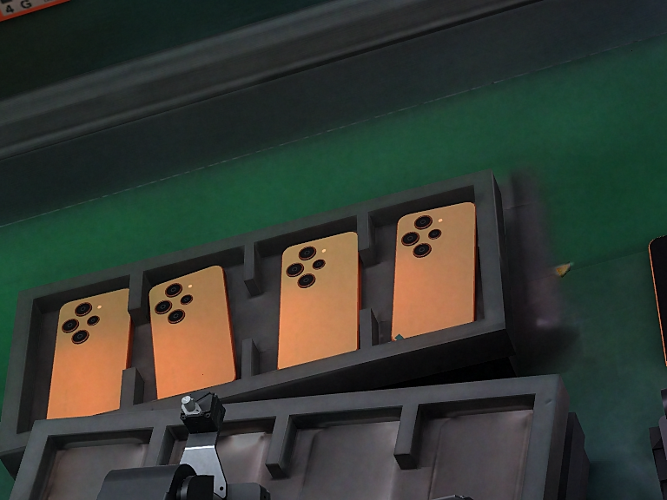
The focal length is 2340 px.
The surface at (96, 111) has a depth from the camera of 8.5 ft.
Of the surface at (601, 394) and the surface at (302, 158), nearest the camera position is the surface at (601, 394).
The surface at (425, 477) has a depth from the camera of 6.2 ft.
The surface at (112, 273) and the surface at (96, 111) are 1.2 ft apart.
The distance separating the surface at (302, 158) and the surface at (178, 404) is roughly 1.3 ft.
